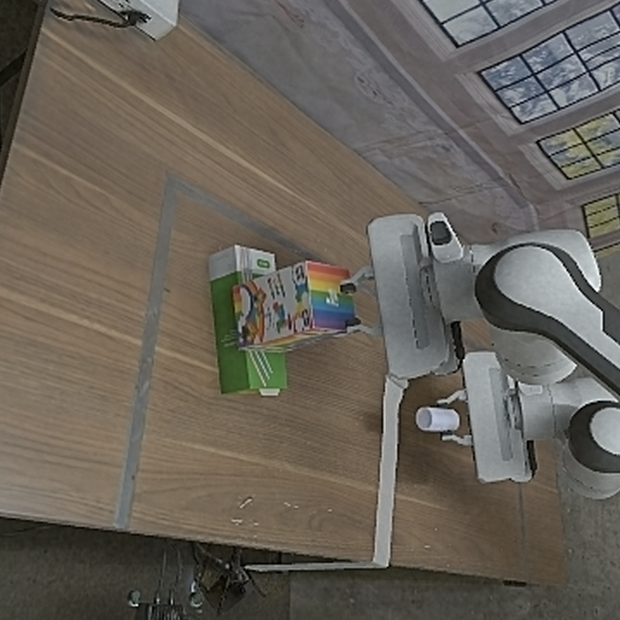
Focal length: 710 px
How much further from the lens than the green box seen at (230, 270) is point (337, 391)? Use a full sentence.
The depth offset of point (337, 391) relative to the green box seen at (230, 270) is 19.1 cm.
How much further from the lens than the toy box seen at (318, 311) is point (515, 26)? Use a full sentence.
The depth offset of point (515, 26) relative to the toy box seen at (318, 311) is 17.1 cm.
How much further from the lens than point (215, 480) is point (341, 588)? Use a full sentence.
The depth offset of point (341, 588) relative to point (215, 480) is 115.6 cm.
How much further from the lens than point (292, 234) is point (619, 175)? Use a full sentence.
The depth offset of point (619, 175) relative to point (292, 234) is 23.7 cm.
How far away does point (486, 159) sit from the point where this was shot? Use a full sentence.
From the lens, point (486, 159) is about 135.2 cm away.
